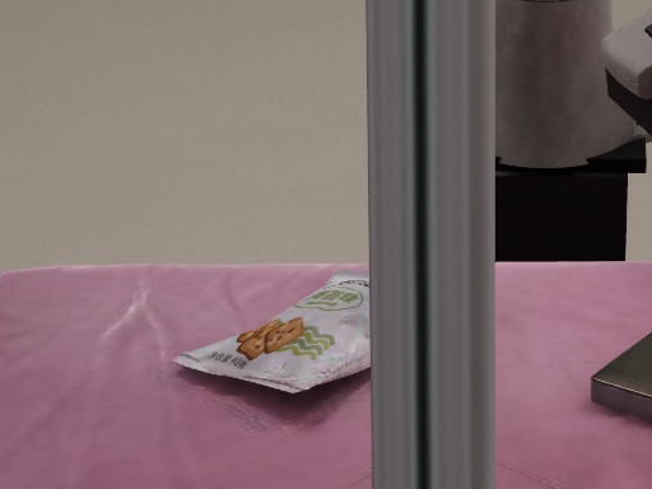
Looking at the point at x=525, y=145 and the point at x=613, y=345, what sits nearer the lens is the point at x=613, y=345.
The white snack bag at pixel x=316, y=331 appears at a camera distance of 1.8 metres.
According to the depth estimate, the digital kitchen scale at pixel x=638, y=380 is 1.7 metres from the camera.
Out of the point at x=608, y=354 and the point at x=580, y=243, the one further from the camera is the point at x=580, y=243.
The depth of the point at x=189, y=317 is 1.9 metres.
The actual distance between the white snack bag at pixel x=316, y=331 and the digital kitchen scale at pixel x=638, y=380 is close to 0.2 metres.
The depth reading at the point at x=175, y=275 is 2.0 metres.
